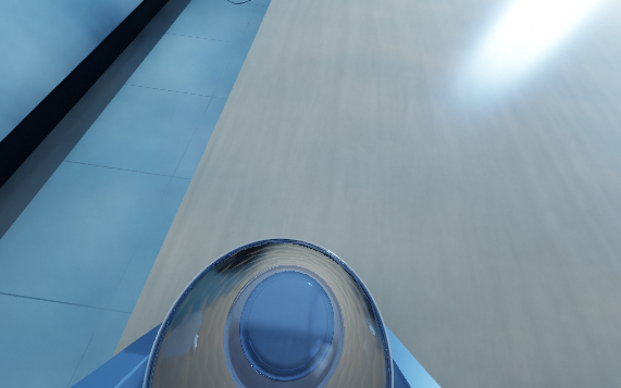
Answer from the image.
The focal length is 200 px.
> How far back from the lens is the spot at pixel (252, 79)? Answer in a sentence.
The estimated depth of the spot at pixel (252, 79) from the camera is 0.282 m.
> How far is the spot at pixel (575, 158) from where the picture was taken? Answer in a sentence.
The estimated depth of the spot at pixel (575, 158) from the camera is 0.251 m.
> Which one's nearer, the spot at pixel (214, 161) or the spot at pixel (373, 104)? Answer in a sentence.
Between the spot at pixel (214, 161) and the spot at pixel (373, 104), the one more in the foreground is the spot at pixel (214, 161).
